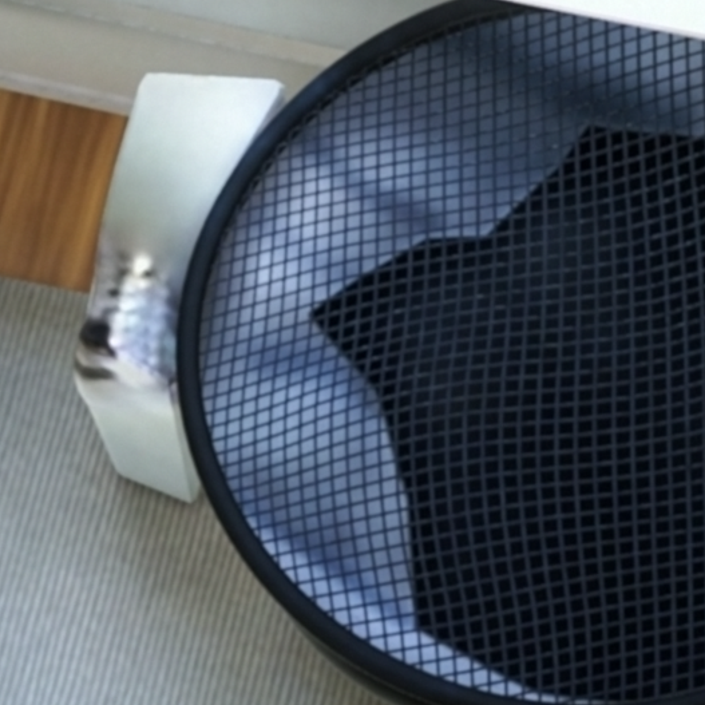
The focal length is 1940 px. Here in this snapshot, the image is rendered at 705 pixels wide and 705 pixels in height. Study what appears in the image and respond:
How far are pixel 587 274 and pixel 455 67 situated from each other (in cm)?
14.2

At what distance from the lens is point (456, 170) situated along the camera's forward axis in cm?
109.7

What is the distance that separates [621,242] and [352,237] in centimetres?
15.0

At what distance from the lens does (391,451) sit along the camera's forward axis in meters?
1.037

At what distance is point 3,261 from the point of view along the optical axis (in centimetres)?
145.5

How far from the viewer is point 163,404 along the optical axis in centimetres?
108.8

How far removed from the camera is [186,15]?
1320 millimetres

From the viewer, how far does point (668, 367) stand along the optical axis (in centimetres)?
99.1

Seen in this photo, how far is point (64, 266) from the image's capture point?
145.6 centimetres

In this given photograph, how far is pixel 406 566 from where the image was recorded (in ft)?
3.227

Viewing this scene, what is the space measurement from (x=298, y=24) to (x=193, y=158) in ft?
0.837

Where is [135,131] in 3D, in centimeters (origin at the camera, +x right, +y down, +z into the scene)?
(-12.1, -12.3, 107.6)

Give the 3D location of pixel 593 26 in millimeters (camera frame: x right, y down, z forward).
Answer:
(131, -179, 1073)
